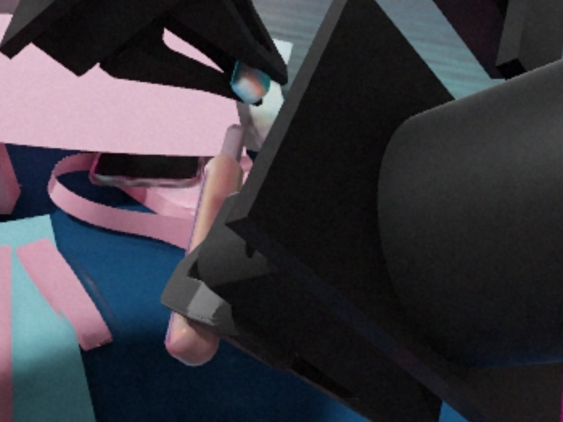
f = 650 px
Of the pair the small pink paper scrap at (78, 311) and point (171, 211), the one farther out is point (171, 211).
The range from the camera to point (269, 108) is 0.540 m.
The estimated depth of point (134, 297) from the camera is 0.428 m.
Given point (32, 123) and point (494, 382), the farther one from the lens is point (32, 123).
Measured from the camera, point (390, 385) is 0.145 m away.
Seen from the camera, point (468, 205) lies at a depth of 0.109 m.
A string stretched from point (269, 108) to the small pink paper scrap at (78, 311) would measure 0.224 m.
